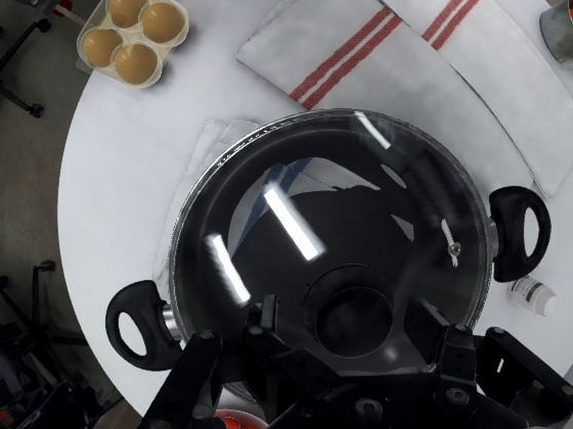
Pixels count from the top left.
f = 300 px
Which is the shorter reach from the fingertips, the small silver pot at [560, 55] or the white towel at [503, 76]? Tell me briefly.
My pick is the white towel.
Does the white shaker bottle at [530, 295] lie left or right of the jaws? Tell me briefly.
Right, I think.
What's the hand-relative offset to the black pot at [140, 306] (centimeters)? Answer in a sentence.
Go 14.2 centimetres to the left, 2.8 centimetres down and 4.1 centimetres forward.
What two moves in the plane normal to the approach direction would put the TCP in line with the spot at [527, 93] (centimeters)? Tell me briefly.
Correction is 26.6 centimetres to the right and 18.5 centimetres up.
